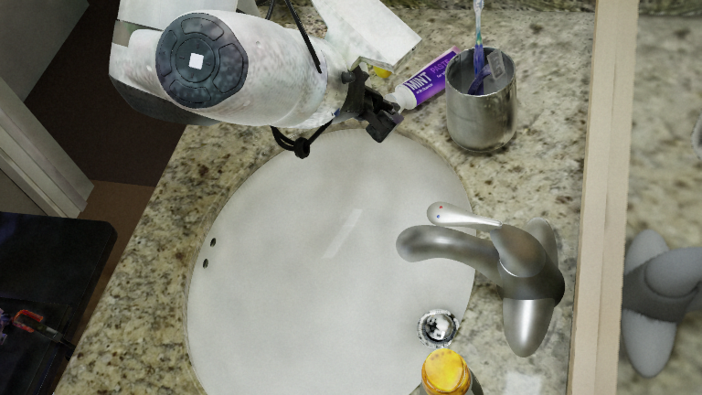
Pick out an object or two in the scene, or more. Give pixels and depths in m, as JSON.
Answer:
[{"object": "metal tap handle", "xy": [437, 218], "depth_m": 0.642}, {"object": "purple razor", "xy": [489, 69], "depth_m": 0.759}]

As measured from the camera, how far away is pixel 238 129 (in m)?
0.931

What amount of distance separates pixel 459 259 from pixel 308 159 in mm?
338

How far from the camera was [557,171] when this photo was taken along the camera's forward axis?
31.19 inches

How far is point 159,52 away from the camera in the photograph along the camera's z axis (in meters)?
0.486

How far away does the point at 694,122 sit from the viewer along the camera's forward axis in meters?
0.241

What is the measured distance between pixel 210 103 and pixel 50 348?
0.594 meters

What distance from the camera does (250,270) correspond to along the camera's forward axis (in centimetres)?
90.9

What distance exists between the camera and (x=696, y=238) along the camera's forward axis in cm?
21.6

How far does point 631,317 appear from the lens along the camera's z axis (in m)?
0.348

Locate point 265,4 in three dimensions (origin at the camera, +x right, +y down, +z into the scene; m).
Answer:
(-0.139, -0.313, 1.073)

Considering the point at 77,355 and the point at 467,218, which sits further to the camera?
the point at 77,355

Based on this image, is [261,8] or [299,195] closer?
[299,195]

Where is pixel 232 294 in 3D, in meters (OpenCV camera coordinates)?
(-0.157, 0.129, 0.881)

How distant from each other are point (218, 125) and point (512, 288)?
0.483 metres

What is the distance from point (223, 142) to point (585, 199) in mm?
511

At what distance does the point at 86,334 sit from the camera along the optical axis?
0.786 metres

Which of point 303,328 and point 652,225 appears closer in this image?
point 652,225
